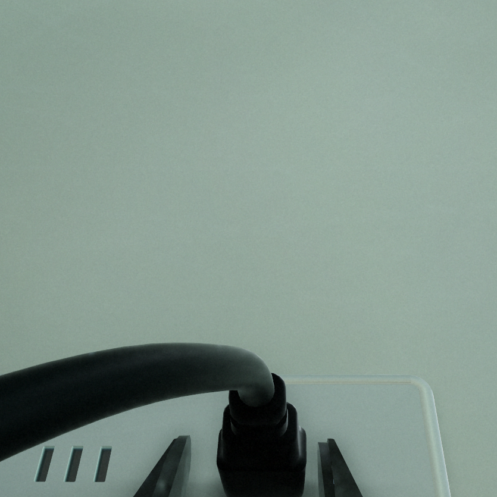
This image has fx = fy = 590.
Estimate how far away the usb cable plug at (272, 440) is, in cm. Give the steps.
Real size ≈ 1.6 cm
Edges: (218, 440), (306, 440)
Apparent size = 306 − 218 = 88 px
Depth = focal length × real size ÷ apparent size = 590 × 1.6 ÷ 88 = 10.7 cm
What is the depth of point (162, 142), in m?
0.204
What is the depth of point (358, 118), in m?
0.213
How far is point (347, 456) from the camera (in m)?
0.128
